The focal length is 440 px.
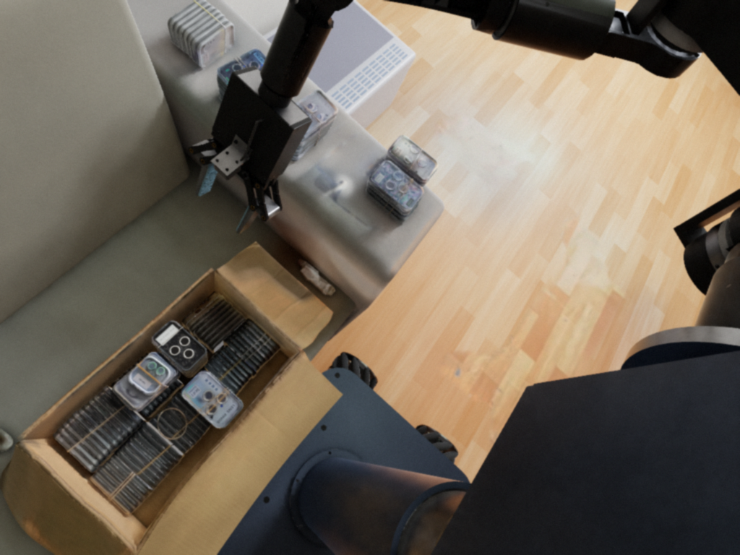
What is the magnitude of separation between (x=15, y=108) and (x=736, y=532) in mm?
806

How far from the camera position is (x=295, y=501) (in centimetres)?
93.8

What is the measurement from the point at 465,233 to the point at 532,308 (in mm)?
376

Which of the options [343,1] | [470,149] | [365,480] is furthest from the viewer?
[470,149]

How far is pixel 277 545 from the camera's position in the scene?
912 millimetres

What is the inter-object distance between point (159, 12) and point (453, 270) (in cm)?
114.8

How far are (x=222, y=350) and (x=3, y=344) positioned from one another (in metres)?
0.364

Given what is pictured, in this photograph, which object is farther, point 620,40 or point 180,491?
point 180,491

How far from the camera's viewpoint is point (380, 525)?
19.37 inches

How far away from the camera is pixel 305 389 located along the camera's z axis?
771mm

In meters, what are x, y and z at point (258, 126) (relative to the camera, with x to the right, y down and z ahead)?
(-0.129, -0.175, 0.508)

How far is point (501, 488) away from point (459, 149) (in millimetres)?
1630

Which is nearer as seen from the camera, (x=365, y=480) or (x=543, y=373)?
(x=365, y=480)

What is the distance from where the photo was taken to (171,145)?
33.01 inches

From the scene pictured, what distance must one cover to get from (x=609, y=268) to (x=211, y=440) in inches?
66.63

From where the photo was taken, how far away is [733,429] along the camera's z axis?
0.222m

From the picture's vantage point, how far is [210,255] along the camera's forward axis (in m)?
0.915

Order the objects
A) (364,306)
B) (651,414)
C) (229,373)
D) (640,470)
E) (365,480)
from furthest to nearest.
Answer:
(364,306), (229,373), (365,480), (651,414), (640,470)

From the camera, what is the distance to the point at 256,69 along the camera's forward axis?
510 millimetres

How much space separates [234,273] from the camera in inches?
31.12

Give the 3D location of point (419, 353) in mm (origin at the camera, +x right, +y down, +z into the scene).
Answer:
(163, 251, 1446)

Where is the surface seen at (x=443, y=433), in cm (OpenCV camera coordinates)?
(23.1, 49.1, 138.4)

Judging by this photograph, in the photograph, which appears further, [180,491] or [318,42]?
[180,491]
